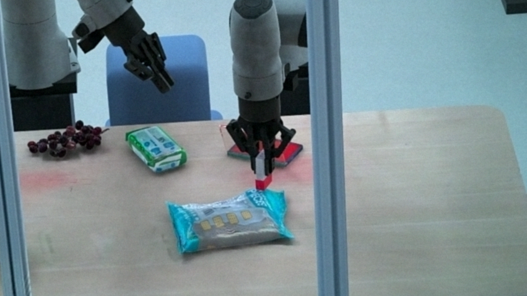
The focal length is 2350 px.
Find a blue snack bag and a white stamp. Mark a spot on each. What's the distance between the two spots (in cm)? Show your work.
Blue snack bag: pixel (236, 224), depth ≈ 421.5 cm
White stamp: pixel (260, 178), depth ≈ 427.0 cm
Gap in the image plane ≈ 9.2 cm
Depth gap = 427.0 - 421.5 = 5.5 cm
Straight-line distance = sqrt(gap in the image plane^2 + depth gap^2) = sqrt(9.2^2 + 5.5^2) = 10.7 cm
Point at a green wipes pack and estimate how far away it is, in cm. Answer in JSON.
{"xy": [156, 147], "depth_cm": 446.8}
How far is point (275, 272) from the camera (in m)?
4.126
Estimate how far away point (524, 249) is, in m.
4.147
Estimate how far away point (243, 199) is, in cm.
428.8
